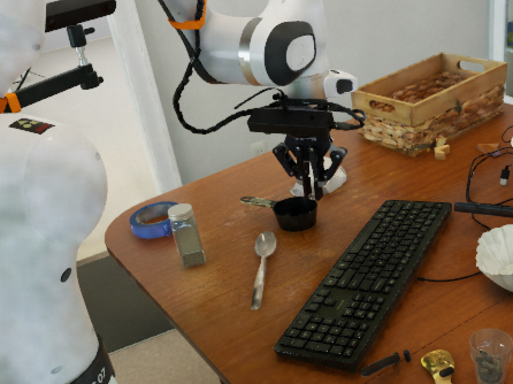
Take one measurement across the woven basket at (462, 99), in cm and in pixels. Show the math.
True size ≈ 36.4 cm
Opposite edges: (359, 134), (507, 70)
Apparent size = √((507 − 359)² + (134 − 70)²) = 161 px
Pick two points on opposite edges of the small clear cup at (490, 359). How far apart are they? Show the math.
True size ≈ 4.7 cm
Opposite edges: (471, 359), (511, 359)
Apparent size = 511 − 471 = 40 px
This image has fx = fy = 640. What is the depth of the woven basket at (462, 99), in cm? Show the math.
Distance = focal length × true size ÷ apparent size = 640 × 36.4 ÷ 161 = 144.7 cm
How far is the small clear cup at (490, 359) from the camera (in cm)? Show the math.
Distance = focal length × true size ÷ apparent size = 640 × 4.7 ÷ 40 = 75.2 cm
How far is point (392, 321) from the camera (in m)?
0.940
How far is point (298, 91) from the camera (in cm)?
100.4
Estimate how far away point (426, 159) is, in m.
1.379
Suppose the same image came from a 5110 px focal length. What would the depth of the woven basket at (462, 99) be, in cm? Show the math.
Distance = focal length × true size ÷ apparent size = 5110 × 36.4 ÷ 161 = 1155.3 cm
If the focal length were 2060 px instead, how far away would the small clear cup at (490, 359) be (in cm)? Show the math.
Distance = focal length × true size ÷ apparent size = 2060 × 4.7 ÷ 40 = 242.1 cm
